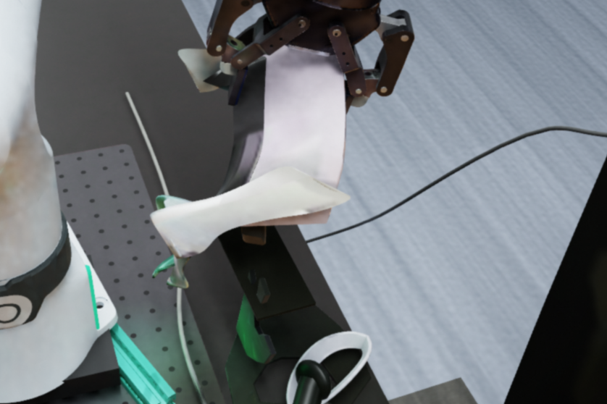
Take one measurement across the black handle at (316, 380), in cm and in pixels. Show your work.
Real size ≈ 4.9 cm
Opposite edges: (295, 365), (336, 394)
Size in pixels = √((336 - 295)² + (394 - 365)²) = 50 px
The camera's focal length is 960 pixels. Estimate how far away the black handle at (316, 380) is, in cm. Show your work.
Depth = focal length · real size / size in pixels = 960 · 4.9 / 50 = 94.1 cm
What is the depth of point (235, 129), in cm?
70.9
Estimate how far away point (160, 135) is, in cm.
119.7
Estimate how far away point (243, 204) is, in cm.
67.9
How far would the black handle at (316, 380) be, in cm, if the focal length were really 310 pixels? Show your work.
Depth = focal length · real size / size in pixels = 310 · 4.9 / 50 = 30.4 cm
